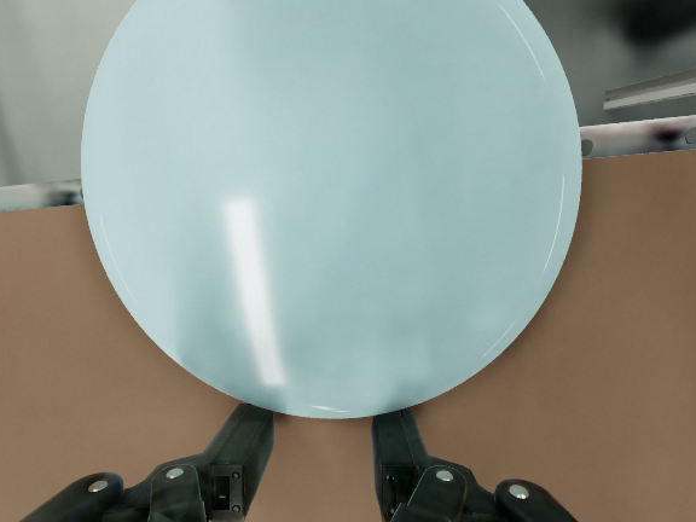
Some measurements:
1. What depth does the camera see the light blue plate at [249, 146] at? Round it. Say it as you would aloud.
twelve centimetres
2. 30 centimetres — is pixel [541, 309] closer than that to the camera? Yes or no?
yes
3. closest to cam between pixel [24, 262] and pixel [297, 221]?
pixel [297, 221]
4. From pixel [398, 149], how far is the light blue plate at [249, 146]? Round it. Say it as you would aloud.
five centimetres
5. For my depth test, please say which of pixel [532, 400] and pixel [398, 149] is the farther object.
pixel [532, 400]
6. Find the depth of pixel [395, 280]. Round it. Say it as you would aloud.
thirteen centimetres
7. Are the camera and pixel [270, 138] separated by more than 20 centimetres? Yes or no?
no
